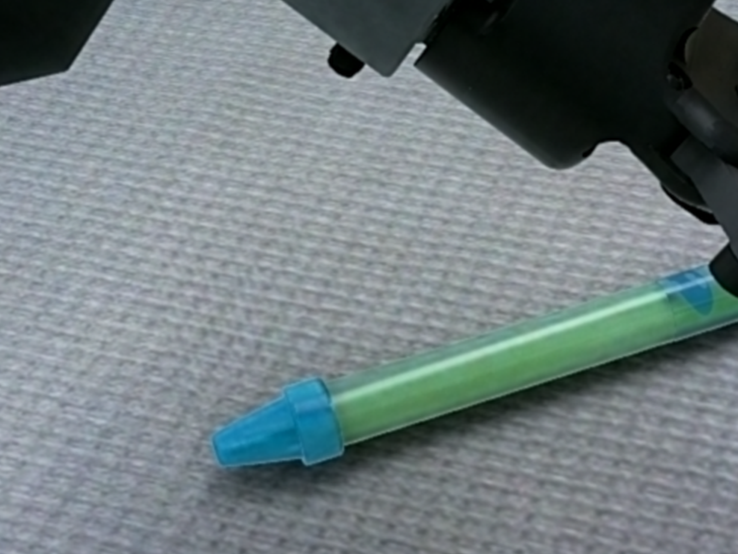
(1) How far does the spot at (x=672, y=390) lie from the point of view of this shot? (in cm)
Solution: approximately 60.4 cm
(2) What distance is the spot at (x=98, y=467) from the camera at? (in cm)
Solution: approximately 60.7 cm
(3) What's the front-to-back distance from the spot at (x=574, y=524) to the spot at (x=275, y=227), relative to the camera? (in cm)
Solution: approximately 13.5 cm
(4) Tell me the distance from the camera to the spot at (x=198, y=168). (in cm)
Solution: approximately 73.2 cm
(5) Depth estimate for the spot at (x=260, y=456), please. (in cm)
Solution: approximately 58.1 cm
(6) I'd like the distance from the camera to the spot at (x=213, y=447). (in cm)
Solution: approximately 58.4 cm
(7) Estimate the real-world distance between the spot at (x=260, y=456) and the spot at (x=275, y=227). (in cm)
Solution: approximately 14.4 cm
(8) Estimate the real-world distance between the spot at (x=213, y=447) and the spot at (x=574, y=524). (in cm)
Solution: approximately 13.2 cm
